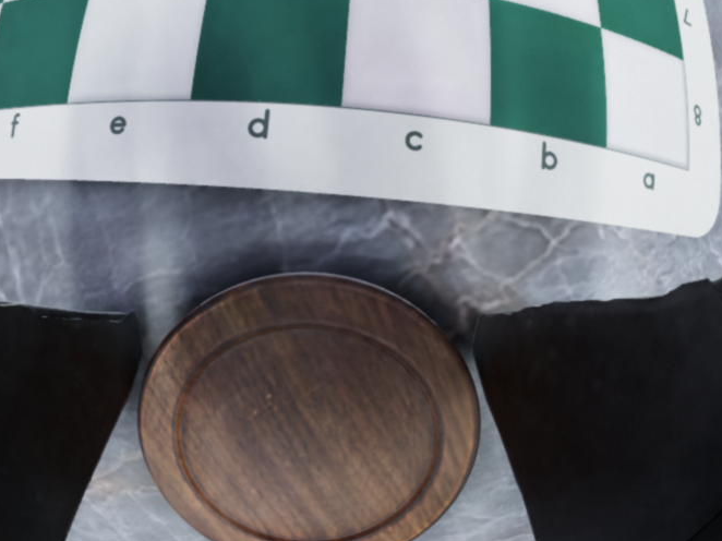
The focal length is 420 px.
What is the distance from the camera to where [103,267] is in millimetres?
96

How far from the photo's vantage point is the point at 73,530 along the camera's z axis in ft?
0.35

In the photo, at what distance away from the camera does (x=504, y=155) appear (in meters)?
0.10

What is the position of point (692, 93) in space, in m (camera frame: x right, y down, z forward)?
(0.112, -0.056, 0.102)

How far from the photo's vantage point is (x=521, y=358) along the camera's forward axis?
7.9 centimetres

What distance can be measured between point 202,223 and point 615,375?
0.299ft

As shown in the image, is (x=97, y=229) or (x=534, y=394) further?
(x=97, y=229)

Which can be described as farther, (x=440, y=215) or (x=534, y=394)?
(x=440, y=215)

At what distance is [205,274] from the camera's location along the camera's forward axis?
0.325ft

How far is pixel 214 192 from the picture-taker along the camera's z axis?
0.316ft

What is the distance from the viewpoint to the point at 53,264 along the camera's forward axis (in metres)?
0.10

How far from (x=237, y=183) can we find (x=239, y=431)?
2.41 inches

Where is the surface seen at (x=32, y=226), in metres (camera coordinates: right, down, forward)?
(-0.091, -0.011, 0.093)

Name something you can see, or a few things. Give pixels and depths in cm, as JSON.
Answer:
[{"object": "brown coaster", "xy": [256, 445], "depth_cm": 10.0}]

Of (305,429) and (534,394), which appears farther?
(305,429)

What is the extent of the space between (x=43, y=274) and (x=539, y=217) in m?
0.14

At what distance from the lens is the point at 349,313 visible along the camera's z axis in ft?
0.31
